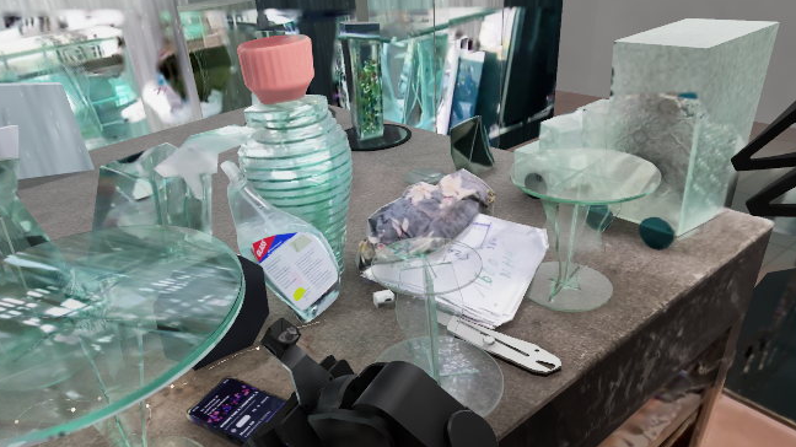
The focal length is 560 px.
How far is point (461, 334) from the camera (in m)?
0.693
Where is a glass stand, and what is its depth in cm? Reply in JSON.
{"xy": [566, 199], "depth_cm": 61.9}
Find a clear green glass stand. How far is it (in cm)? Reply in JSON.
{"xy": [429, 292], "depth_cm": 52.0}
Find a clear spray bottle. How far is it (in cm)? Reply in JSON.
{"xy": [264, 232], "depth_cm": 71.3}
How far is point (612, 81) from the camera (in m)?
0.783
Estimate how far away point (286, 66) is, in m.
0.736
